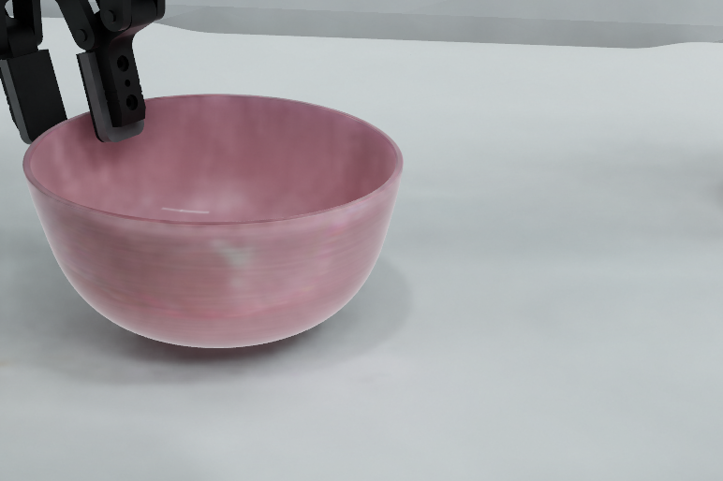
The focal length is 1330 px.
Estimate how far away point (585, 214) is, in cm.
69.7
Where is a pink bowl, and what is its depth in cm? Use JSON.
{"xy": [210, 203], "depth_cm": 60.9}
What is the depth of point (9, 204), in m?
0.66
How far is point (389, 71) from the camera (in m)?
0.89
